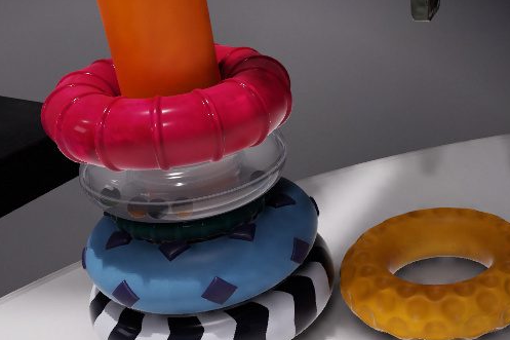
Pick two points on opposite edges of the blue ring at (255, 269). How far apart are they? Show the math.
True span ~ 9.0 cm
Edge pixels: (89, 274), (316, 229)
Apparent span = sqrt((316 - 89)**2 + (274 - 229)**2) = 231 px
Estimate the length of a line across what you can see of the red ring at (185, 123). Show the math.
True span ~ 9.1 cm
Edge pixels: (43, 127), (291, 93)
Apparent span = sqrt((291 - 43)**2 + (127 - 93)**2) = 250 px
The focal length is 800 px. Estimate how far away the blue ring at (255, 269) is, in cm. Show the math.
Depth = focal length * true span / apparent span = 800 * 9.0 / 231 = 31.2 cm
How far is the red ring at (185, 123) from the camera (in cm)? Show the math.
Depth = focal length * true span / apparent span = 800 * 9.1 / 250 = 29.1 cm
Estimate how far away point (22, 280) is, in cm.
163.3
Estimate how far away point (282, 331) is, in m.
0.310
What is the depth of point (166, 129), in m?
0.271
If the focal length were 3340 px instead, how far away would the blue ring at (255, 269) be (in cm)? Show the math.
Depth = focal length * true span / apparent span = 3340 * 9.0 / 231 = 130.1 cm
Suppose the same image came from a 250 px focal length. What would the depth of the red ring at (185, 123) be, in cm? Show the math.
Depth = focal length * true span / apparent span = 250 * 9.1 / 250 = 9.1 cm
